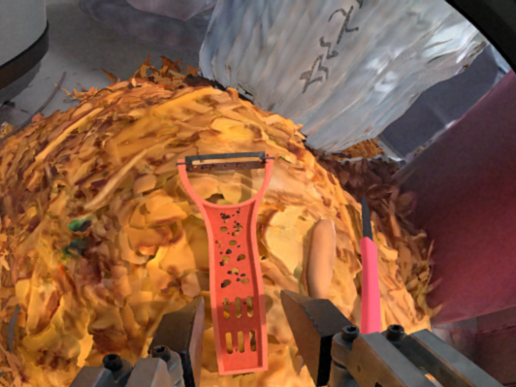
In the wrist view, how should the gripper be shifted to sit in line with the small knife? right 82mm and down 17mm
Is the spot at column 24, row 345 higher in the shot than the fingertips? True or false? false
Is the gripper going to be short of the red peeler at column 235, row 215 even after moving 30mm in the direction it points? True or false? false
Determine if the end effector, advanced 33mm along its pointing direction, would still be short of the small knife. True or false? false
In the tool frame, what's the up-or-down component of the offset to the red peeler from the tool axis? up 40mm
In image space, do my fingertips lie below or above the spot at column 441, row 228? below
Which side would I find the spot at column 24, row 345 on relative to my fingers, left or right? left
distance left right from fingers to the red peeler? left 3mm
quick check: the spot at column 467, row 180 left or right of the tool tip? right
